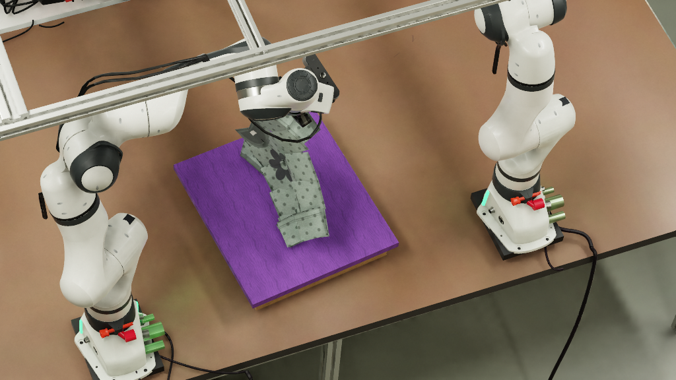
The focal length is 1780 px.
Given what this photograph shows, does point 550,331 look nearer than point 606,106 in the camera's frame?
No

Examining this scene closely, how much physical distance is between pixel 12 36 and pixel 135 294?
0.897 metres

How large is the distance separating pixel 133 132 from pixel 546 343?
1882 mm

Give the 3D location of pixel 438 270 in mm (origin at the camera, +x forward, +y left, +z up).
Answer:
(4550, -255, -206)

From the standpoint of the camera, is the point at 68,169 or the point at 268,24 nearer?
the point at 68,169

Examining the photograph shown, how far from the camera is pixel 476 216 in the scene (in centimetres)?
464.8

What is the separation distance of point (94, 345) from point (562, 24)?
165.2cm

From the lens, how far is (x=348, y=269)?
4529 mm

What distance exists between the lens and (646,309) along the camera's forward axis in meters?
5.353

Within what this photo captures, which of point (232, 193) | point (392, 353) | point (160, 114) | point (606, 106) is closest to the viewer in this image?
point (160, 114)

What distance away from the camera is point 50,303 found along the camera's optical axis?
14.573ft

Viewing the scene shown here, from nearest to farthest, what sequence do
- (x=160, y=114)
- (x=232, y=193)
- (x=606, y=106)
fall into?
(x=160, y=114) < (x=232, y=193) < (x=606, y=106)

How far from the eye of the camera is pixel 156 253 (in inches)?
178.64

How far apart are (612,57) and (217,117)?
1114 millimetres

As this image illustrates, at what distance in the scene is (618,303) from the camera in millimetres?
5361

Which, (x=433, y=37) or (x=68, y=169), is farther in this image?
(x=433, y=37)

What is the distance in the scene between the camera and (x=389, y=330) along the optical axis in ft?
17.290

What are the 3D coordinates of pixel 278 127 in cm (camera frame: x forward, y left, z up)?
(429.2, 14.2, 15.0)

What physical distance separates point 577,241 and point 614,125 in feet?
1.298

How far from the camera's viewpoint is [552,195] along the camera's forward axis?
4.695 meters

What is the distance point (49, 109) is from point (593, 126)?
1.986m

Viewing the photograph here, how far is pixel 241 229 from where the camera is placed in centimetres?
449.9

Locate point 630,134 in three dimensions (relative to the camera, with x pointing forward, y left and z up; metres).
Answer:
(4.819, -0.789, 0.151)
